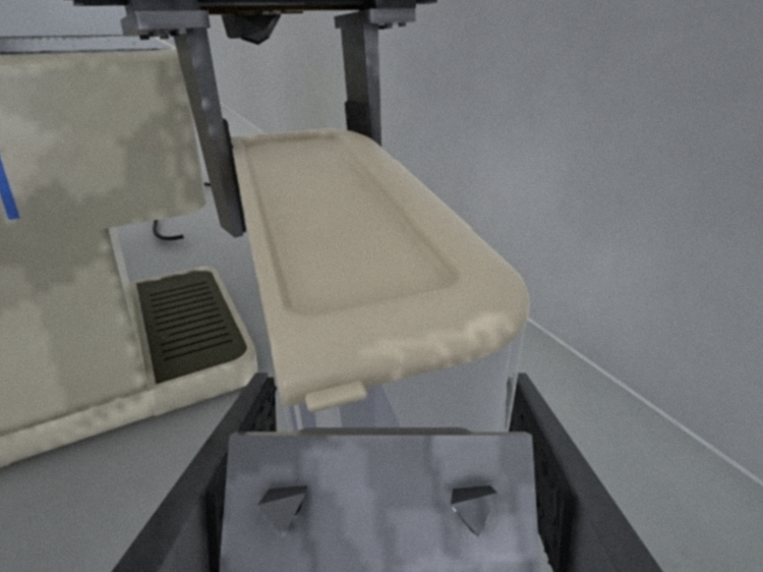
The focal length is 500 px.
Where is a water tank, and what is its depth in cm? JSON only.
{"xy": [383, 307], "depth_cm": 11.4}
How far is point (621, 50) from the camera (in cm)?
39.0
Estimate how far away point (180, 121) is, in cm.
34.7
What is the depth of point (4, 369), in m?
0.347
